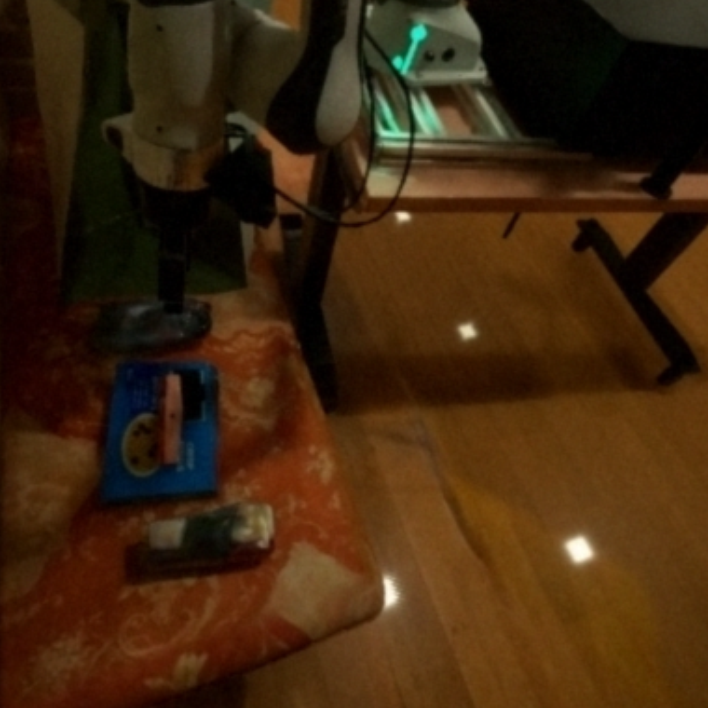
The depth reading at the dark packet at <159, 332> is 79.2 centimetres.
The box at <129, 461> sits 67.6 centimetres from the camera.
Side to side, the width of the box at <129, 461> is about 14.3 centimetres.
